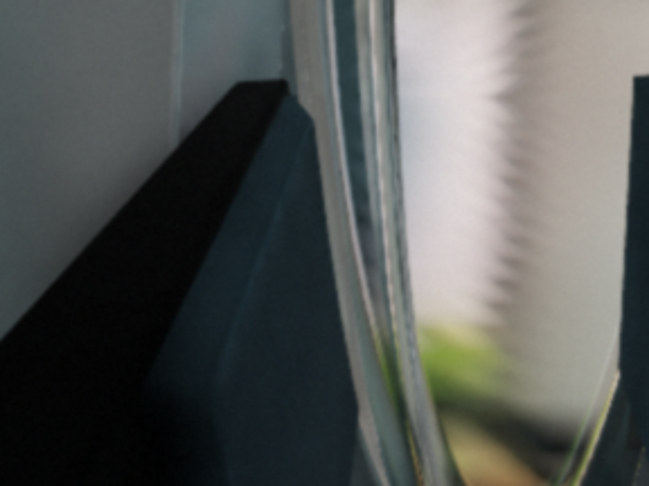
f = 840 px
Which is the more faraway one, the point at (120,262) or the point at (70,3)? -> the point at (70,3)
Let me know the depth of the point at (43,408). Answer in mm. -> 32 mm
Out of the point at (70,250) and the point at (66,424), which is closer in? -> the point at (66,424)
Estimate how far from the lens the point at (312,349) is. Answer in mm. -> 54 mm
